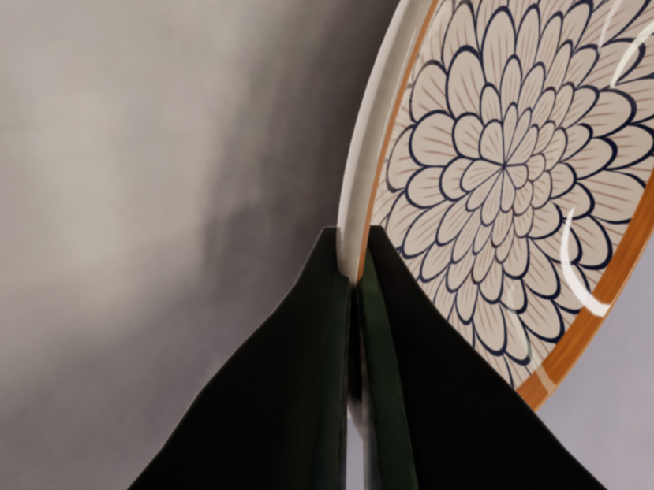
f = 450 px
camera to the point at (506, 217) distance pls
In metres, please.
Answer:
0.174
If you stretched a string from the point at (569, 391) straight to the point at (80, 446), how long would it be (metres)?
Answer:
0.309
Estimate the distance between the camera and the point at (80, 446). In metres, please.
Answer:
0.104
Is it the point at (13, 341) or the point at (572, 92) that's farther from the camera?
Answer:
point at (572, 92)
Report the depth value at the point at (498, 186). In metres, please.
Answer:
0.160
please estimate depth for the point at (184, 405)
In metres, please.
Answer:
0.121
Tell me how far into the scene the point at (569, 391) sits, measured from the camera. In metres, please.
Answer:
0.308
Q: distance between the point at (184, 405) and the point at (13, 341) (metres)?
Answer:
0.049
